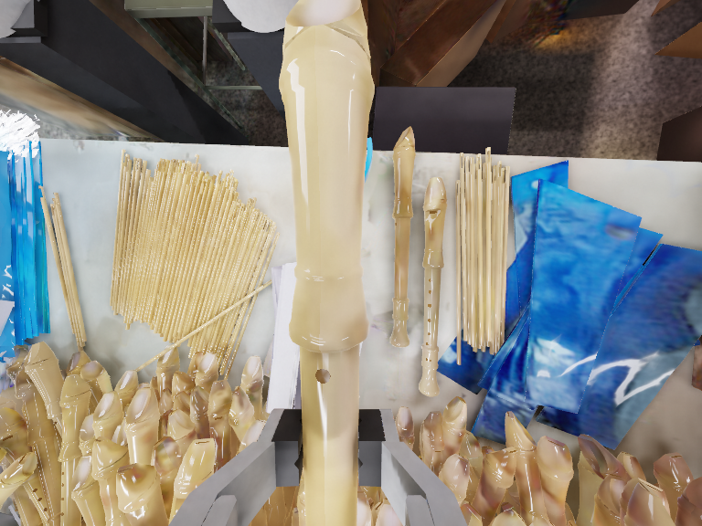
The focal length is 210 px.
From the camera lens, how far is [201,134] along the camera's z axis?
73.4cm

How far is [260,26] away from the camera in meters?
0.32

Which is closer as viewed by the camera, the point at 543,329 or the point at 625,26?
the point at 543,329

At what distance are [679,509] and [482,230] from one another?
345 mm

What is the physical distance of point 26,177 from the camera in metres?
0.39

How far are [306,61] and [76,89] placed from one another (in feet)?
2.82

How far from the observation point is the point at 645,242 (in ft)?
0.91

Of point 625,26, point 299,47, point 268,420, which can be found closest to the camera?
point 299,47

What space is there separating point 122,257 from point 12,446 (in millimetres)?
341

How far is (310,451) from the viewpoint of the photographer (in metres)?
0.08

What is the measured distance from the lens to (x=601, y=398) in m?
0.31

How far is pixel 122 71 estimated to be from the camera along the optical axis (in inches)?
19.79

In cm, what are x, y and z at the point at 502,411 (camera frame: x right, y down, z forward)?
(23.0, 22.6, 32.3)

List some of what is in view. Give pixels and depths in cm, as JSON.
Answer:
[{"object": "thin beige rod", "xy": [495, 304], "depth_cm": 31.6}, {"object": "cream recorder", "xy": [310, 69], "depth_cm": 6.1}]

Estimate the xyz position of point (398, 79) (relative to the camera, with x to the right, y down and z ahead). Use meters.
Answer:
(0.150, -0.582, 0.676)

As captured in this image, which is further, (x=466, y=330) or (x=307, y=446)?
(x=466, y=330)

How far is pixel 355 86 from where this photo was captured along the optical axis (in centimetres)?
6.5

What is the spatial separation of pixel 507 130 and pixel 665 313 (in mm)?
390
